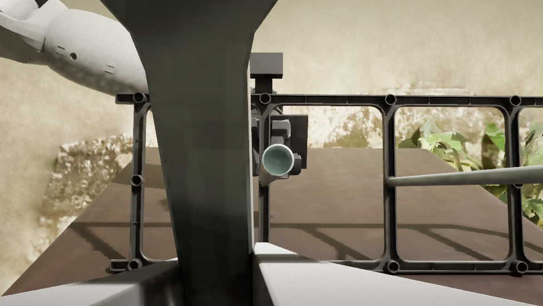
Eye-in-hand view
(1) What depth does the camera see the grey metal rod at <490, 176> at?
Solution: 286 mm
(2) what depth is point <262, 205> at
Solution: 520 mm
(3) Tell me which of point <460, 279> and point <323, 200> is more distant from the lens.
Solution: point <323, 200>
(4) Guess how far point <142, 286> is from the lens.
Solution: 60 mm
